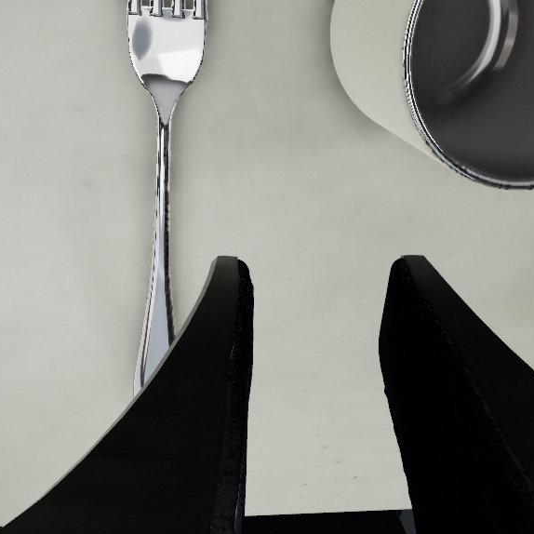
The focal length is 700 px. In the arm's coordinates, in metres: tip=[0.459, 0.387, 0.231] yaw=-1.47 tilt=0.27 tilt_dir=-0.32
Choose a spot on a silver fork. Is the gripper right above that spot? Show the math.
Silver fork: pixel (159, 30)
Where the gripper would land: (236, 133)
Offset right in the image ≈ -0.026 m
Offset up in the image ≈ 0.034 m
Image right, in the arm's axes = (cos(yaw), sin(yaw)) = (cos(-1.47), sin(-1.47)) = (0.101, -0.995)
Image up, in the arm's axes = (-sin(yaw), cos(yaw)) = (0.995, 0.101)
Move = offset right * image right + offset up * image up = -0.026 * (0.101, -0.995) + 0.034 * (0.995, 0.101) = (0.031, 0.029) m
Goal = tip + move = (0.459, 0.387) + (0.031, 0.029) = (0.490, 0.416) m
Length of the move = sqrt(0.031^2 + 0.029^2) = 0.042 m
Lined up (within 0.02 m)? 0.042 >= 0.02, so no
